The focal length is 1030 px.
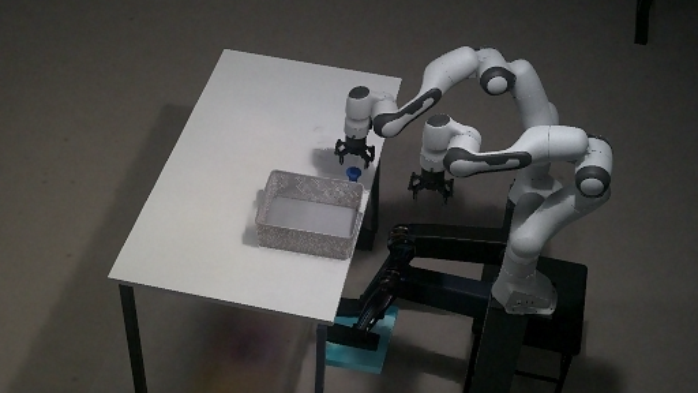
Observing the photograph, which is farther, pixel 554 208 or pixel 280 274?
pixel 280 274

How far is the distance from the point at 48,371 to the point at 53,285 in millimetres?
454

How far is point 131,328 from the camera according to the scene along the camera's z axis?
3635 millimetres

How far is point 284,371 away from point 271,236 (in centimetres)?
82.4

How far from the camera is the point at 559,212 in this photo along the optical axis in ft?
10.510

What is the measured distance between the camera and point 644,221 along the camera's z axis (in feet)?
15.991

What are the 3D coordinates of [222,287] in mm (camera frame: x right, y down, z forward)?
(-420, 302, 3443)

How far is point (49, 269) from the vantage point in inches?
175.87

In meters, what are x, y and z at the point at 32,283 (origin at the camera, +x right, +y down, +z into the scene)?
(-1.351, 0.369, 4.406)

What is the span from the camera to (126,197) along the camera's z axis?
15.800ft

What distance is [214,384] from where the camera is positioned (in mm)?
4076

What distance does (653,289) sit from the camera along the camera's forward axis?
4.561 m

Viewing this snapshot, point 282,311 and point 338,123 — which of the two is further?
point 338,123

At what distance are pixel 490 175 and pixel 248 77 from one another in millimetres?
1404

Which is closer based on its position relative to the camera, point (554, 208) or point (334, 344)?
point (554, 208)

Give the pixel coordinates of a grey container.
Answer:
(307,217)

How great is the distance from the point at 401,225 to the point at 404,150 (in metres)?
1.202

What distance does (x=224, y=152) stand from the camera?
393.7 centimetres
